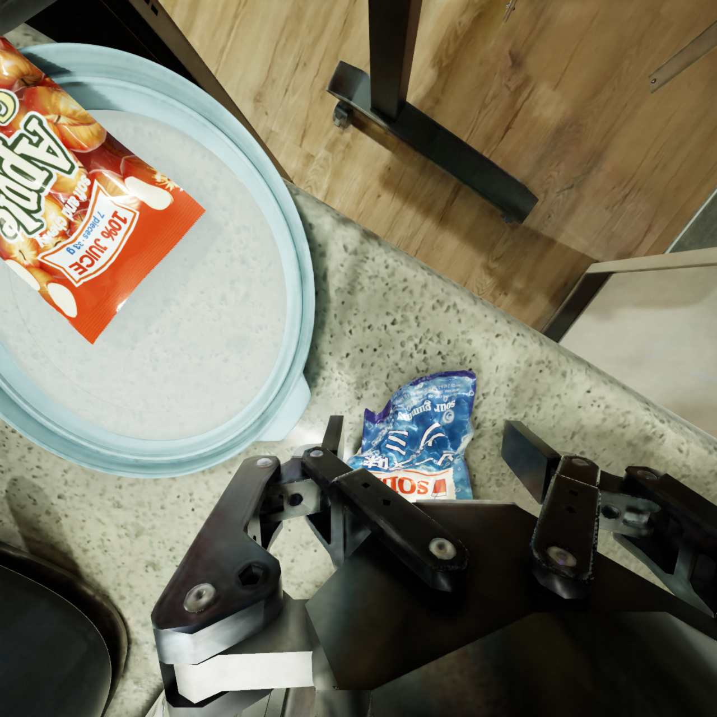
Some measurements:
<question>What depth does the camera see the point at column 451, row 513 at?</question>
<answer>Approx. 3.3 in.</answer>
<question>Work out how far the red snack bag at column 131, row 217 is from the camera's viewpoint.</question>
<answer>Approx. 5.8 in.</answer>
<question>Depth to the point at column 581, row 676, please.</question>
<answer>Approx. 1.2 in.</answer>
<question>What's the depth of the point at column 433, row 110 in this frame?</question>
<answer>Approx. 34.7 in.</answer>
<question>Along the viewing direction, how far away is the point at column 470, row 139?</question>
<answer>Approx. 35.2 in.</answer>
<question>Camera-wise, the point at column 375, row 449 or the point at column 464, row 107, which is closer?</question>
<answer>The point at column 375, row 449.</answer>
<question>distance from camera to the point at column 93, row 703?</question>
<answer>Approx. 8.2 in.</answer>
